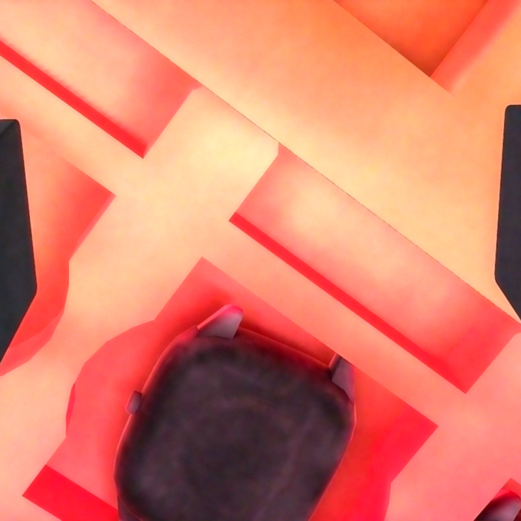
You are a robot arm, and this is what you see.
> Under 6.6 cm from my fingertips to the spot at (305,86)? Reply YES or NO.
YES
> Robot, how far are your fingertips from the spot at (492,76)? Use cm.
The spot at (492,76) is 4.8 cm away.
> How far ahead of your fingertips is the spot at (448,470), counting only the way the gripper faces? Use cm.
The spot at (448,470): 6.8 cm.
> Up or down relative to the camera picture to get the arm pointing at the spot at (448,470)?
Needs to go down.
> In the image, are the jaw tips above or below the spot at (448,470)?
The jaw tips appear above the spot at (448,470) in the image.
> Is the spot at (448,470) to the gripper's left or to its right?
Should be right.
